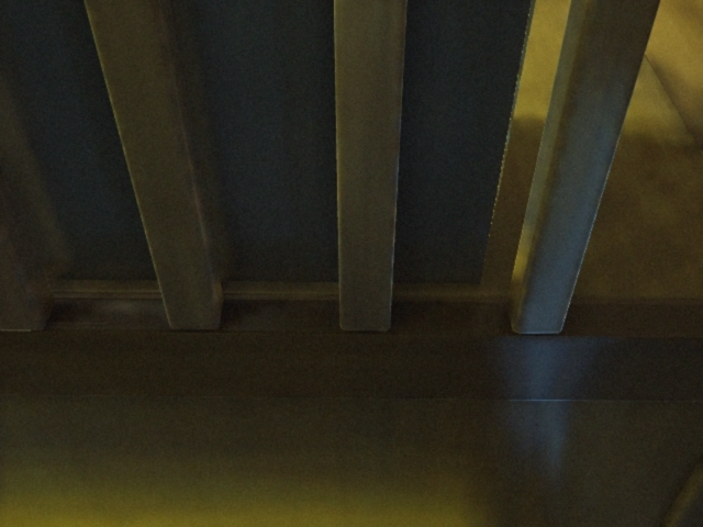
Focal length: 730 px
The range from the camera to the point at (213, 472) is 0.270 metres.
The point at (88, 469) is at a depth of 0.269 metres.
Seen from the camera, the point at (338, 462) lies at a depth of 0.264 metres.
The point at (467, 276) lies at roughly 0.223 metres from the camera.
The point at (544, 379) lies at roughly 0.225 metres from the camera.
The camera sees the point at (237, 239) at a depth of 0.213 metres.
